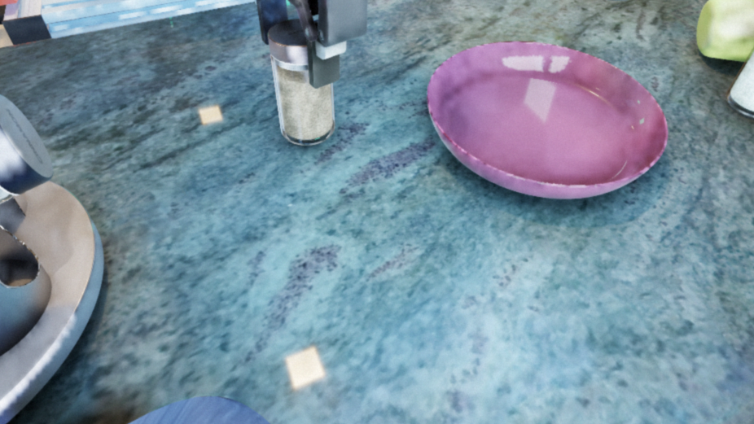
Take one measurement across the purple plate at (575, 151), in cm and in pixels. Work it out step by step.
Physical size: about 18.3 cm
Edges: (426, 97), (665, 144)
Size in pixels = sqrt((665 - 426)^2 + (144 - 97)^2) = 244 px
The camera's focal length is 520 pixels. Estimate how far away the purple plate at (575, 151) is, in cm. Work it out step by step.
Distance from the camera = focal length * physical size / size in pixels = 520 * 18.3 / 244 = 39.0 cm
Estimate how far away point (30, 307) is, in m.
0.263
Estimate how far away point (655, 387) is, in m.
0.275
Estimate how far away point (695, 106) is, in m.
0.456
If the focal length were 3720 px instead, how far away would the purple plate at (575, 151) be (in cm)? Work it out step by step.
Distance from the camera = focal length * physical size / size in pixels = 3720 * 18.3 / 244 = 279.0 cm
